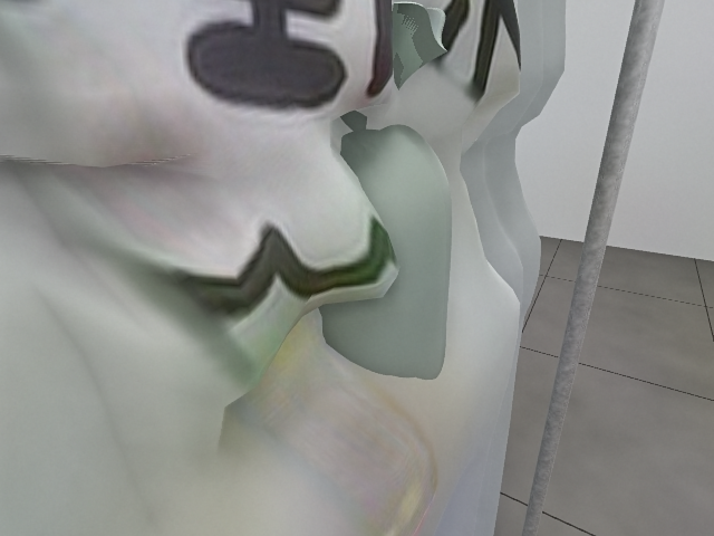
Give me the range from the camera to pixel (229, 398).
a) 8.2 in b) 2.5 in c) 1.4 in d) 4.5 in

d

Find the depth of pixel (136, 85).
a) 5.5 in b) 3.2 in

b

ok so pixel (134, 318) and pixel (298, 396), which one is further away from the camera in this shot
a) pixel (134, 318) b) pixel (298, 396)

b

Can you tell how much farther the camera is from pixel (594, 319) than from pixel (37, 429)?
a) 38.0 in b) 24.1 in c) 94.8 in d) 60.0 in

d

